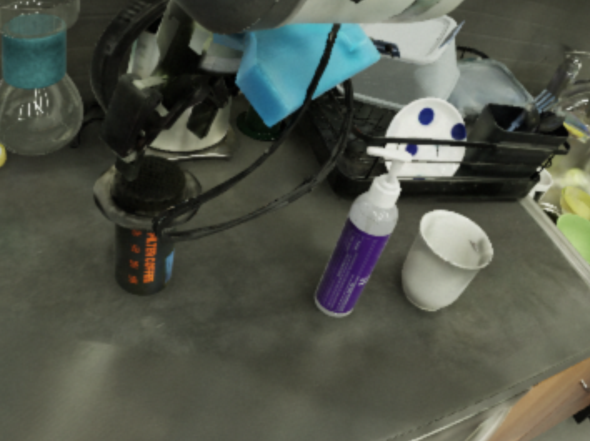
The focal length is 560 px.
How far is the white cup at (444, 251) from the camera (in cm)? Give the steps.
Physical span: about 12.0 cm
Edge pixels: (405, 296), (472, 221)
Span in pixels = sqrt((472 - 405)^2 + (296 - 221)^2) = 101 px
Distance from the camera = focal length * physical span / span in pixels = 560 * 12.0 / 101 = 66.5 cm
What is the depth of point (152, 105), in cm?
36.7
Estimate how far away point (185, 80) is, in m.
0.385
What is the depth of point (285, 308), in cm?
61.5
